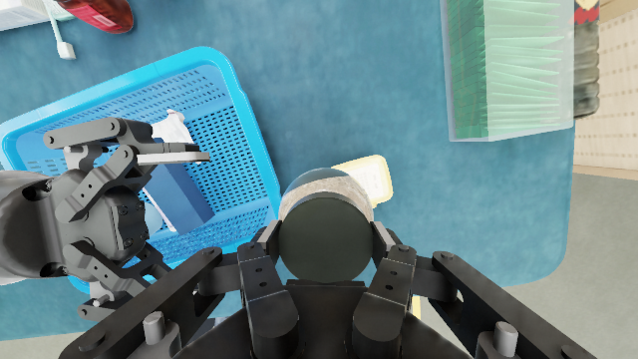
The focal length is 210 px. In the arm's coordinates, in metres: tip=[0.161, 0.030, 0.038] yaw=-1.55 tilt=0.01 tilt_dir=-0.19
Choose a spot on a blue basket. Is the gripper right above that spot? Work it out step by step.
Blue basket: at (24, 129)
Going straight down, the gripper lands at: (325, 230)
Offset right in the picture: about -0.399 m
Offset up in the picture: about 0.080 m
Picture right, in the arm's axes = (cos(yaw), sin(yaw)) = (cos(-1.55), sin(-1.55)) = (0.021, -1.000)
Picture up, in the arm's axes = (-sin(yaw), cos(yaw)) = (1.000, 0.021)
Move = offset right * picture right + offset up * picture up = -0.399 * (0.021, -1.000) + 0.080 * (1.000, 0.021) = (0.072, 0.401) m
Target = tip + move = (0.161, 0.030) + (0.072, 0.401) = (0.233, 0.431) m
Length of the move = sqrt(0.072^2 + 0.401^2) = 0.407 m
Lined up (within 0.02 m)? 0.407 >= 0.02, so no
